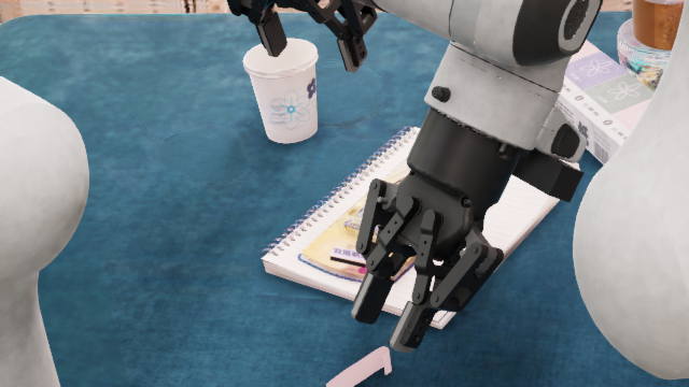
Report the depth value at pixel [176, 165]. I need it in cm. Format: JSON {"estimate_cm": 141.1}
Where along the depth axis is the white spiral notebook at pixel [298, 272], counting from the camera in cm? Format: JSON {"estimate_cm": 121.0}
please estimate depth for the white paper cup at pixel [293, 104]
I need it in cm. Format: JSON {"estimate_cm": 139.4}
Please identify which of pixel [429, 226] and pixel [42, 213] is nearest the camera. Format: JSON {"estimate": "pixel [42, 213]"}
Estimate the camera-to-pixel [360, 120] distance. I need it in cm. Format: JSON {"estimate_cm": 144.1}
